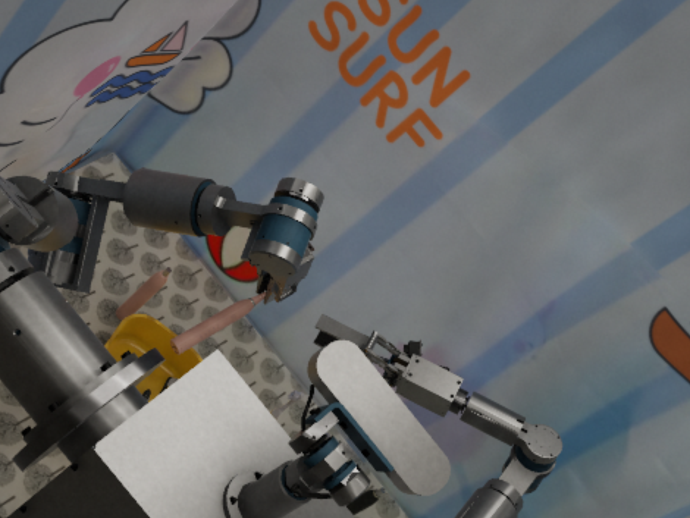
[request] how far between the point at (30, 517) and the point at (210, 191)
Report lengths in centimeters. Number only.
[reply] 45
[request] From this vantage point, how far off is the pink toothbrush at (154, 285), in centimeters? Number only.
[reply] 168
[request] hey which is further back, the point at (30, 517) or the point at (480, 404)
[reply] point at (480, 404)
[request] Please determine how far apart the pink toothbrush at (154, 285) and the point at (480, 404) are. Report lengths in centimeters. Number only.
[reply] 54
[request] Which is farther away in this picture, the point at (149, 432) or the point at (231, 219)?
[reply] point at (231, 219)
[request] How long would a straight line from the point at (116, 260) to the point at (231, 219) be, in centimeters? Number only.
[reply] 58
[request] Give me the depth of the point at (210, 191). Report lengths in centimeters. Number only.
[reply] 128
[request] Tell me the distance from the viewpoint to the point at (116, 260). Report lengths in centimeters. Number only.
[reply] 181
